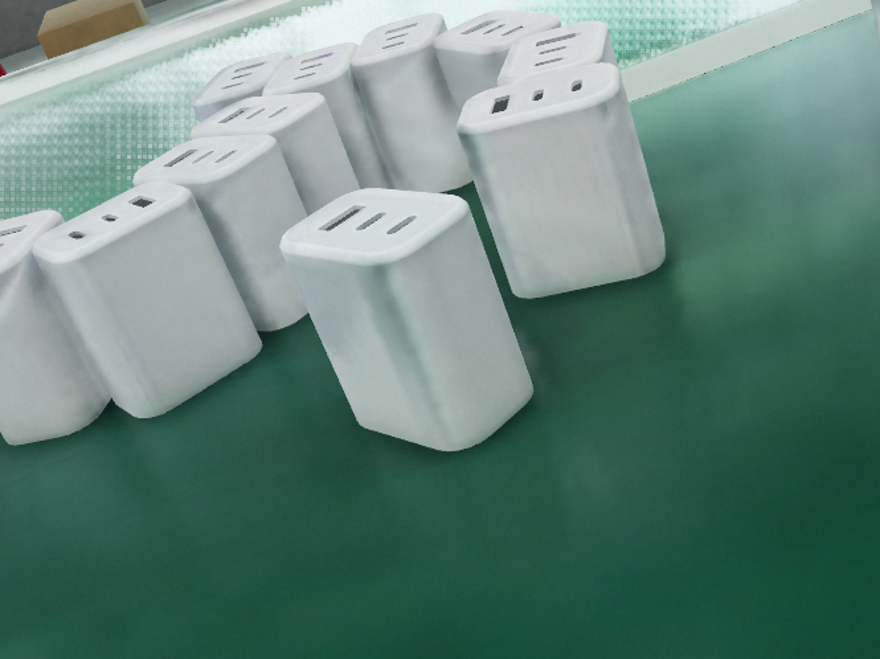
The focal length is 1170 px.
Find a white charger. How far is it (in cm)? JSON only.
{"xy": [365, 295], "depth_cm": 25.1}
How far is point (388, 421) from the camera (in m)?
0.28
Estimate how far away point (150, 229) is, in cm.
31.0
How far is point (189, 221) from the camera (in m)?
0.32
